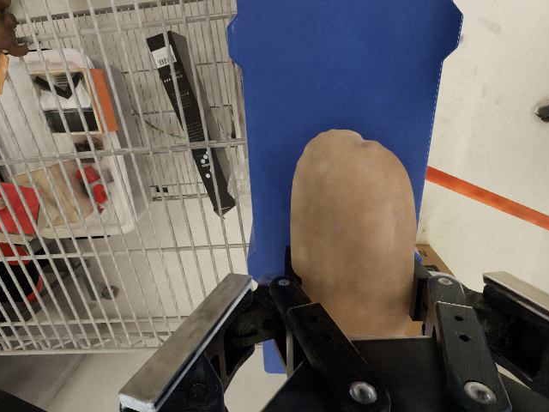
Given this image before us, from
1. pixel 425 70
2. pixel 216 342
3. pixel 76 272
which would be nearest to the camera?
pixel 216 342

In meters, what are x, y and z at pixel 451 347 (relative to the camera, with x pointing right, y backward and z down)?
(0.047, -0.079, 0.037)

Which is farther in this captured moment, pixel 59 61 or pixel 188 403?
pixel 59 61

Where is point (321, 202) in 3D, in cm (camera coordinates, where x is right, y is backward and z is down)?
(1.7, -11.0, -0.1)

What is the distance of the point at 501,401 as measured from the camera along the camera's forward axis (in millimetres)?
64

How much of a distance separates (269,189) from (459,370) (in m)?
0.121

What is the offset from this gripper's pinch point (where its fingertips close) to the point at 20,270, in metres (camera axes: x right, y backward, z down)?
(-0.718, -0.655, 0.144)

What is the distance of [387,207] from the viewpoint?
0.107 meters

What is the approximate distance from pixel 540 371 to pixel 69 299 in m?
0.466

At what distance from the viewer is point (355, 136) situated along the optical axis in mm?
117

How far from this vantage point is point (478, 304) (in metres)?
0.112

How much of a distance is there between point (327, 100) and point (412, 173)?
61mm

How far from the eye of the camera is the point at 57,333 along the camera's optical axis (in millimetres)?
421

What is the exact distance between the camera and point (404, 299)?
12.4cm

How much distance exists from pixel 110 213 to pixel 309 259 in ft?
2.788

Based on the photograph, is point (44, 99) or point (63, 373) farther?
point (63, 373)

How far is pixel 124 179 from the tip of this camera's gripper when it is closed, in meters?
0.753

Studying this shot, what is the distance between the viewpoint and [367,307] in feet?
0.389

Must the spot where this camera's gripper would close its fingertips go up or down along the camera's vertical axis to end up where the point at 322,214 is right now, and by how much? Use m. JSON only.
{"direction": "up", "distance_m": 0.026}

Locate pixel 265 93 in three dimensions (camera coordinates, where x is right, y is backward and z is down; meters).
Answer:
(-0.004, -0.153, -0.056)

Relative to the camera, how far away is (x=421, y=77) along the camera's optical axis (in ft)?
0.475

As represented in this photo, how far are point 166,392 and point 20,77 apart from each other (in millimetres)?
909

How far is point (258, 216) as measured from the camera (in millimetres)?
179

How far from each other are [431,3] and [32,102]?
88.8 cm

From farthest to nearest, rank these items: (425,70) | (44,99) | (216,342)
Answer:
(44,99) > (425,70) > (216,342)

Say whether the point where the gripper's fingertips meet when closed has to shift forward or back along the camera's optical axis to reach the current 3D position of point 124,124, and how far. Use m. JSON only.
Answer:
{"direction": "forward", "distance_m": 0.133}

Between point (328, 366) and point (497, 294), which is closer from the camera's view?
point (328, 366)
